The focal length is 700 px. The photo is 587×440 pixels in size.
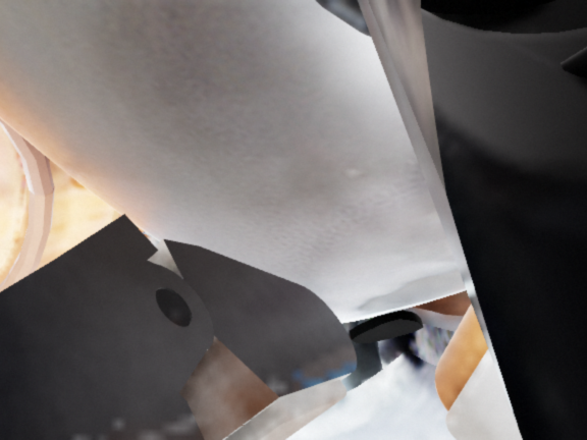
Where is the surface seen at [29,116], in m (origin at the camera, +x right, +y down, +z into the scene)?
(-0.047, -0.018, 0.124)

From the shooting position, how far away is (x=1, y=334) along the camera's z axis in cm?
5.2

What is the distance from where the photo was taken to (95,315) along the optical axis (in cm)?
6.2

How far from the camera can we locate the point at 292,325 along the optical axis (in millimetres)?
95

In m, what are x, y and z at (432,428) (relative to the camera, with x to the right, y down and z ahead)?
(0.038, 0.057, 0.191)

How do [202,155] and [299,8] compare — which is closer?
[299,8]

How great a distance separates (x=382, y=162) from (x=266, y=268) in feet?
0.151

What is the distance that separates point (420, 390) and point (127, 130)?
4.36 inches

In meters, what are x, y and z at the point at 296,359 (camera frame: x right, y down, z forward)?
(0.000, 0.018, 0.089)

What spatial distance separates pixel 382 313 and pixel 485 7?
101mm

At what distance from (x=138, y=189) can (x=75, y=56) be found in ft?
0.116

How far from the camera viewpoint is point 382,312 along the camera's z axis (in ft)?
0.583

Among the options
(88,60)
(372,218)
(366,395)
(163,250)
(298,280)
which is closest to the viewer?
(163,250)

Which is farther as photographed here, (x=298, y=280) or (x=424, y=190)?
(x=298, y=280)

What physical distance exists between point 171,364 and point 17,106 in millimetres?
75

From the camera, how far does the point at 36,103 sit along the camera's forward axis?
118 mm

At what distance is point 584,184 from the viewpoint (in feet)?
0.164

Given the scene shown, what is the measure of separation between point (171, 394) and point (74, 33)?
60mm

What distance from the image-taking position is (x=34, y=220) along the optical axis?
0.543 feet

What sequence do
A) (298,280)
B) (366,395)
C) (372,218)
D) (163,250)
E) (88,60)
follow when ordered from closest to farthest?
(163,250) < (88,60) < (372,218) < (298,280) < (366,395)

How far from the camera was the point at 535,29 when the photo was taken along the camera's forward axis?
90 millimetres

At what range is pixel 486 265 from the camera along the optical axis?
31mm

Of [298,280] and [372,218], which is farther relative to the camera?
[298,280]
